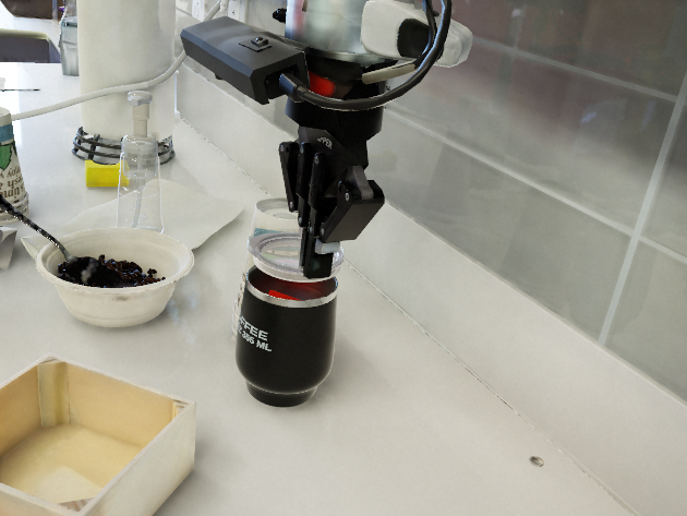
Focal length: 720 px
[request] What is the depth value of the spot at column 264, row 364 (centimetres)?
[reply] roughly 61.1 cm
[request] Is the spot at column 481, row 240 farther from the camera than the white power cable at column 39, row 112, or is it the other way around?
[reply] the white power cable at column 39, row 112
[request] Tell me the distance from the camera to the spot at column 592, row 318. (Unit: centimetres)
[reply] roughly 60.9 cm
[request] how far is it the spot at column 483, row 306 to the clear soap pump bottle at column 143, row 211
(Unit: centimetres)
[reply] roughly 43.8 cm
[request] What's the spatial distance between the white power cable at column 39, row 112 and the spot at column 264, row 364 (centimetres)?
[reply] roughly 67.1 cm
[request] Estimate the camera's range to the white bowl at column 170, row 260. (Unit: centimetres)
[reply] roughly 79.2 cm
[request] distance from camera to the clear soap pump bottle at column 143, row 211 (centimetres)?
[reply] roughly 89.1 cm
